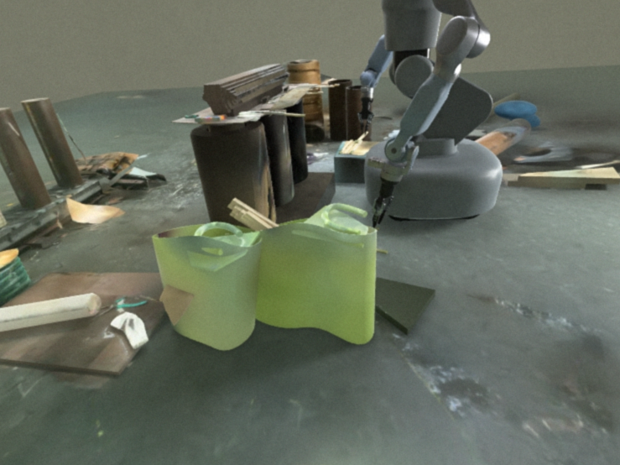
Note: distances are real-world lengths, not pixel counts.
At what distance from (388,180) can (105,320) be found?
1.033 meters

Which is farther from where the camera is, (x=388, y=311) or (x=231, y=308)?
(x=388, y=311)

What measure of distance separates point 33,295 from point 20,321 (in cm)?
21.8

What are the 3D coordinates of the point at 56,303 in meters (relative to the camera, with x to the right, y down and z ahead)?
(-0.795, 0.223, 1.132)

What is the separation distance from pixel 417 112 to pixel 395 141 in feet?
0.368

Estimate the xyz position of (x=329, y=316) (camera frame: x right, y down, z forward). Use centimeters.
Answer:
(5.4, 23.4, 101.6)

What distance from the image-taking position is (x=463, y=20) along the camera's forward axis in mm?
946

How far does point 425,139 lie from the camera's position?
148.3 centimetres

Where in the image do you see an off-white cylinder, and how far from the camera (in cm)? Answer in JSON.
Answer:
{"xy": [42, 316], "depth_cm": 111.7}

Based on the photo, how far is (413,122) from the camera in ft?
3.658

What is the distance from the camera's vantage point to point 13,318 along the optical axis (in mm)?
1106

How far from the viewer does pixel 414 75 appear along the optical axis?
1.345 m

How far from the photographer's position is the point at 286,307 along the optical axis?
1.040 m

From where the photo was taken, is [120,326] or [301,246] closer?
[301,246]

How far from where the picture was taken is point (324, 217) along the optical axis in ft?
2.994

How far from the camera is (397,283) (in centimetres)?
118.4

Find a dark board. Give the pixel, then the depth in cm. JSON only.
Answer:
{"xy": [401, 299], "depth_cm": 111.5}

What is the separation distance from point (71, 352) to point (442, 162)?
4.690ft

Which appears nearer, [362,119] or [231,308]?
[231,308]
